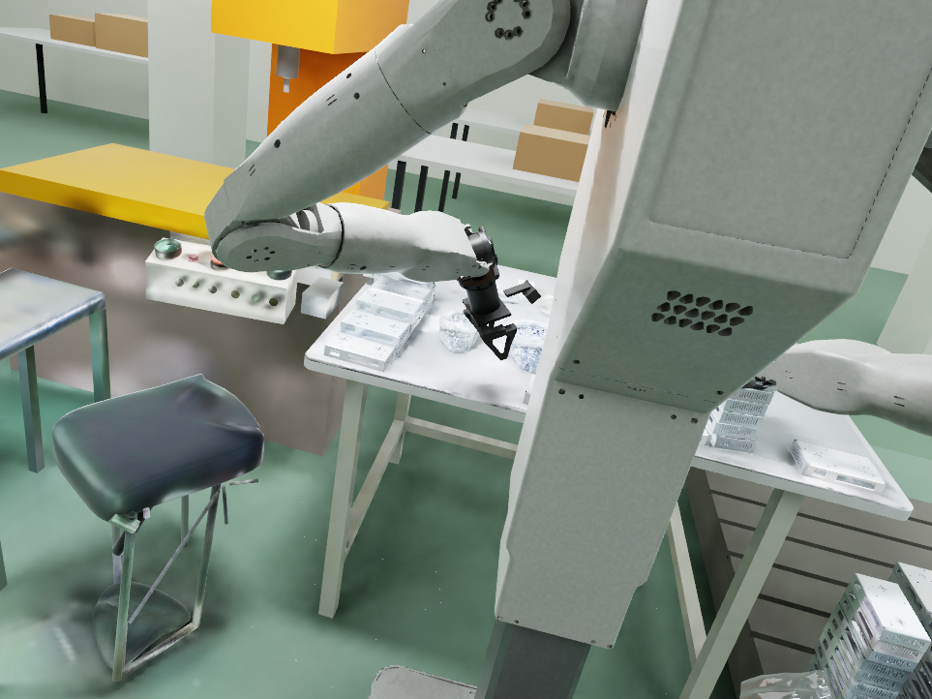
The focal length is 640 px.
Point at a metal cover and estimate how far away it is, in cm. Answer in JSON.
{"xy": [856, 470], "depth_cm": 121.4}
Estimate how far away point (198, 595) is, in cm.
152.9
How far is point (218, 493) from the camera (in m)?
1.405
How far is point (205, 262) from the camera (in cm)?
168.2
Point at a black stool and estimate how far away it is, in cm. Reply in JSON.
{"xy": [158, 431], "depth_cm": 138.2}
